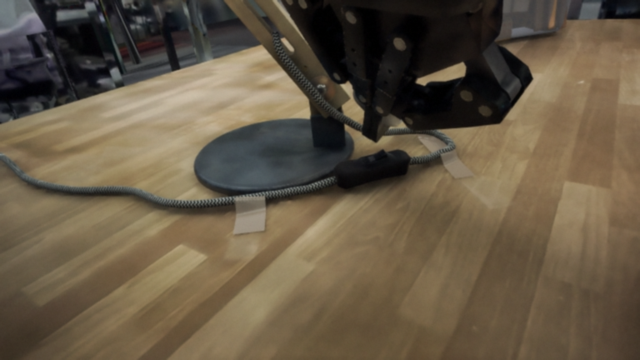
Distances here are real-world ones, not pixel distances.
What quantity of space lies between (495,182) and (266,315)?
192 mm

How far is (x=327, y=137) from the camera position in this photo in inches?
12.65

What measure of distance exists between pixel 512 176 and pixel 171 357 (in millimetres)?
254

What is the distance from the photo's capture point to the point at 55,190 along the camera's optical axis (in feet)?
1.052

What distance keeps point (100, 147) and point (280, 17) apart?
0.888 ft

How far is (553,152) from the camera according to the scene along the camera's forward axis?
300mm

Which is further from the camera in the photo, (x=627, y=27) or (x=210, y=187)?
(x=627, y=27)

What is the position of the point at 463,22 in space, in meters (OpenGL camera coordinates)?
(0.051, 0.056, -0.130)

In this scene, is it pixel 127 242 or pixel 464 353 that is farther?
pixel 127 242

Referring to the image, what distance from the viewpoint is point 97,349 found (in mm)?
178

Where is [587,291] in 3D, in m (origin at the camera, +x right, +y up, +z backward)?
(0.132, -0.055, -0.179)

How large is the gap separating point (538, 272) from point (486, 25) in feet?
0.434

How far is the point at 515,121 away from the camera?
1.184ft

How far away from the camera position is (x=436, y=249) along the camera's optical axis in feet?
0.706

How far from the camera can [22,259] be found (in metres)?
0.245

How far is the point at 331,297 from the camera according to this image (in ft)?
0.628

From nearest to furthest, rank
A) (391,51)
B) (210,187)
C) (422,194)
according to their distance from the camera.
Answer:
(391,51) → (422,194) → (210,187)
